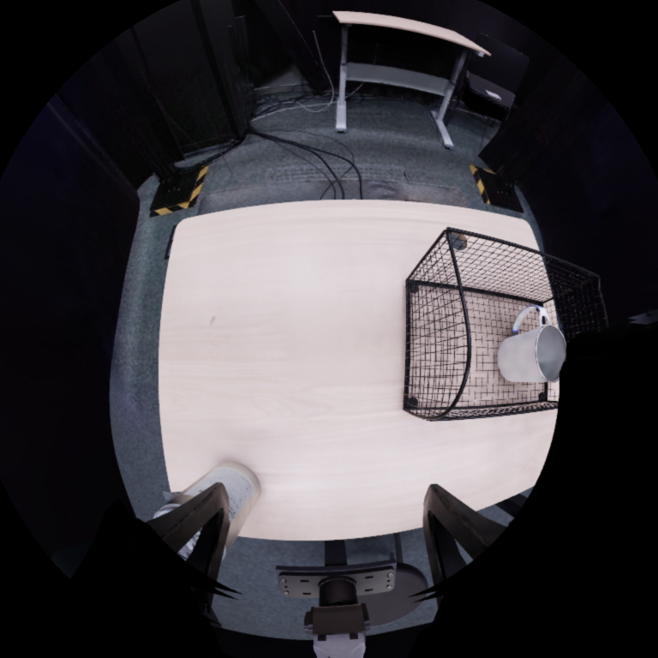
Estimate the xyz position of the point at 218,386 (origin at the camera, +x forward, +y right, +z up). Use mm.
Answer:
(355, -171, -90)

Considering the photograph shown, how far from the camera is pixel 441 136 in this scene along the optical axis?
1220 mm

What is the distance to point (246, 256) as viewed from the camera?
39.6 cm

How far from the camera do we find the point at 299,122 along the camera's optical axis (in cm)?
125.7

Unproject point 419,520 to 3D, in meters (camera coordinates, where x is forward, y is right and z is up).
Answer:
(0.314, 0.153, -0.324)

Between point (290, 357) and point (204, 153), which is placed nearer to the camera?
point (290, 357)

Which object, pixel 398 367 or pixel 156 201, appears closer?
pixel 398 367

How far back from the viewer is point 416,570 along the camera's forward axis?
454 millimetres

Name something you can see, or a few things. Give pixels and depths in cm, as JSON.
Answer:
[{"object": "mug", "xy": [533, 346], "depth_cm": 26.9}, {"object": "black wire mesh basket", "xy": [543, 397], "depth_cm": 34.7}]

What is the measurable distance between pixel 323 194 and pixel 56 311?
135.8 centimetres

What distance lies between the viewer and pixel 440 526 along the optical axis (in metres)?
0.07

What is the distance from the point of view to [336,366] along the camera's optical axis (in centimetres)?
36.4

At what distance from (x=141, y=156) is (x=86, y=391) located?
4.080ft

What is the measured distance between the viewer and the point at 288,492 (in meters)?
0.33

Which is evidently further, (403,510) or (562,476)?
(403,510)

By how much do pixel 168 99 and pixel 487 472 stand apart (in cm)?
192.4

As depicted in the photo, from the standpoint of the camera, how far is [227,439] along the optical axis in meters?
0.34

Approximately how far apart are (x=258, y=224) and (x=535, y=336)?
0.49m
